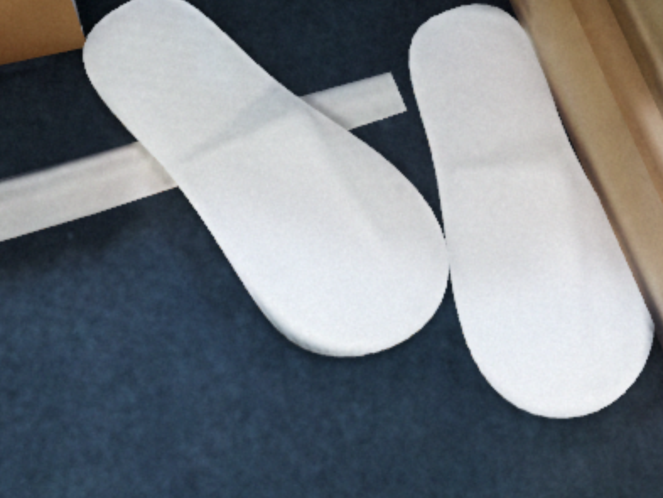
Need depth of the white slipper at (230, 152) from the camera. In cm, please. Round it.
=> 78 centimetres.
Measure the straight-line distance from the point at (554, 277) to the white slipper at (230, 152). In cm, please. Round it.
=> 21 centimetres.
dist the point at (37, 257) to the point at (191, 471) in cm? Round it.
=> 16 centimetres.
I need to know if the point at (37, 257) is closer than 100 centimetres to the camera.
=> Yes.
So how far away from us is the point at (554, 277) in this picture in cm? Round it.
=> 76 centimetres.
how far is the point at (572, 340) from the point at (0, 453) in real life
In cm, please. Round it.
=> 33 centimetres.
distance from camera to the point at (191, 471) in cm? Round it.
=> 71 centimetres.
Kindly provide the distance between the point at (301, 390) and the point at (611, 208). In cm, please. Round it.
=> 22 centimetres.
